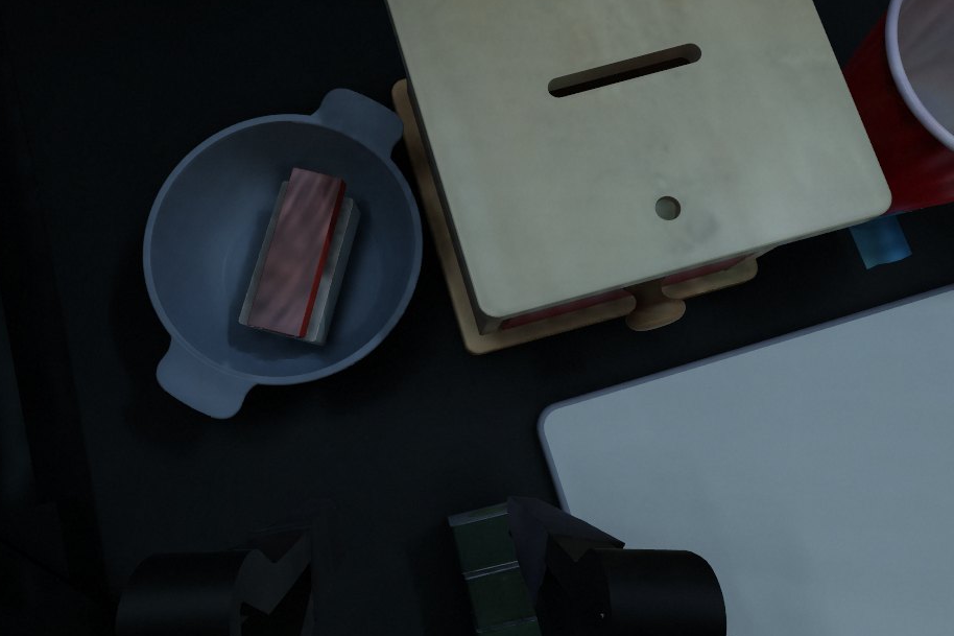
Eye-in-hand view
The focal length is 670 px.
### what's the forward distance to the toy salmon slice near <305, 267> from the fingertips along the tool axis
Roughly 116 mm ahead of the tips.

### Tell me whether the wooden toy coin box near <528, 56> is left or right of the end effector.
Should be right.

### How far are the gripper fingertips from pixel <339, 430>?
Distance is 139 mm.

